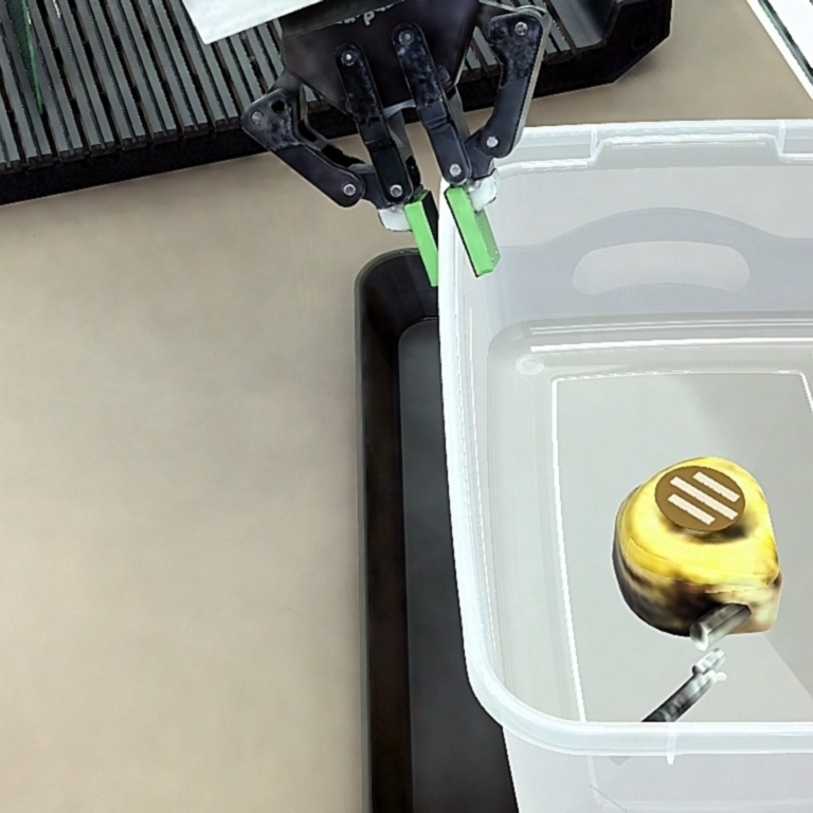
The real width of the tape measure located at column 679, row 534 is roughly 6.5 centimeters.
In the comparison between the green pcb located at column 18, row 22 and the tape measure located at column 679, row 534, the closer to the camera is the tape measure.
